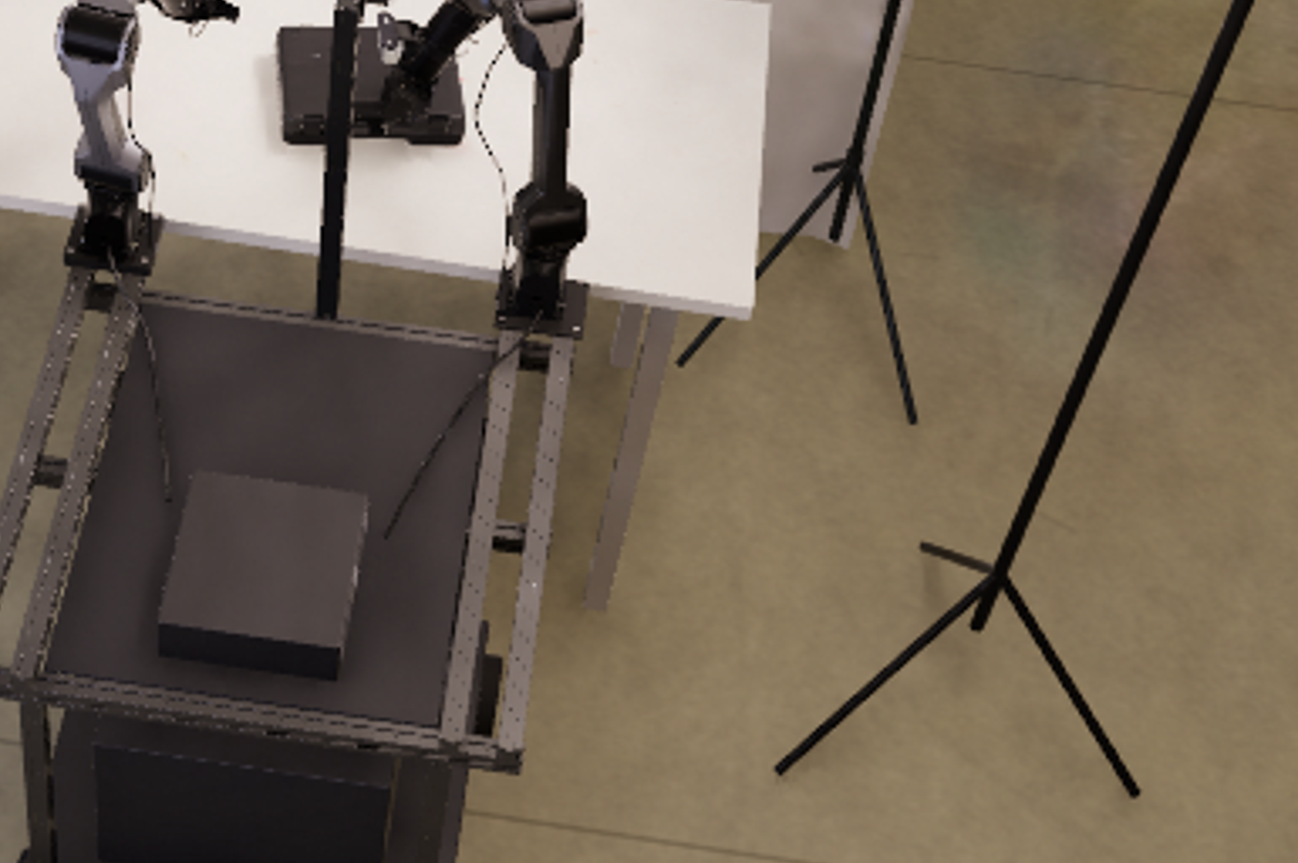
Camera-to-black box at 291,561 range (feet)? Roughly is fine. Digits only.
11
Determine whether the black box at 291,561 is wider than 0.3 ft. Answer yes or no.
Yes
